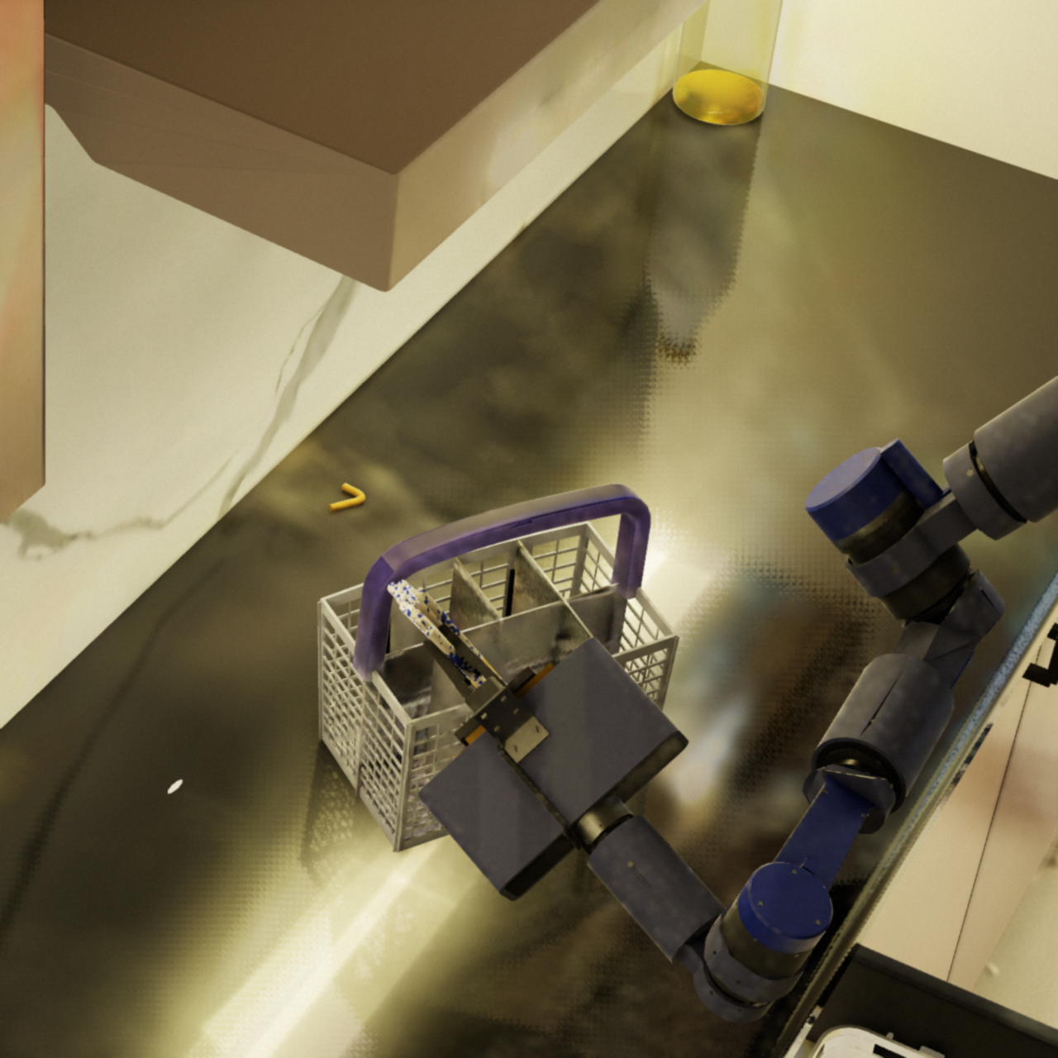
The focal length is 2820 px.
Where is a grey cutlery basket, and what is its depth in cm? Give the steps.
Position in the image: (397, 699)
Edges: (326, 745), (645, 559)
Apparent size = sqrt((645 - 326)^2 + (745 - 559)^2) = 369 px
Real size ≈ 25.6 cm
Depth = focal length * real size / apparent size = 2820 * 25.6 / 369 = 195.6 cm
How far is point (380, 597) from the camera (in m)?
1.815
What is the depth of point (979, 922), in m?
2.780
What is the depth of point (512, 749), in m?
1.751
